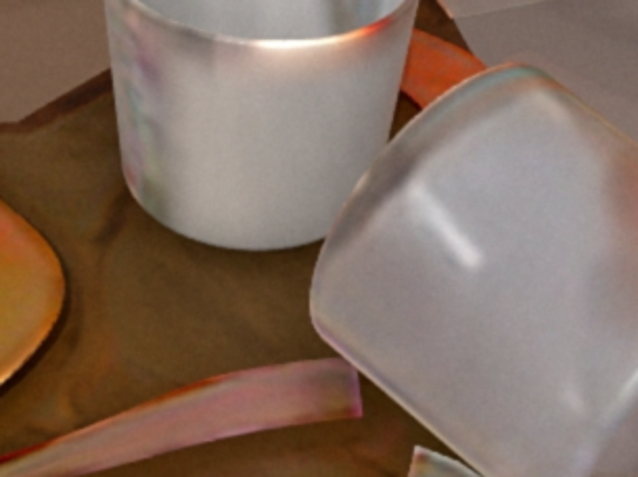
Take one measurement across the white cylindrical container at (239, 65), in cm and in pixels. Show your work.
Actual size ≈ 3.9 cm
Edge pixels: (111, 65), (403, 65)
Apparent size = 403 - 111 = 292 px
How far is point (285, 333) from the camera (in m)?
0.15
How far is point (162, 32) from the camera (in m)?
0.14
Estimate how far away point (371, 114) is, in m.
0.15
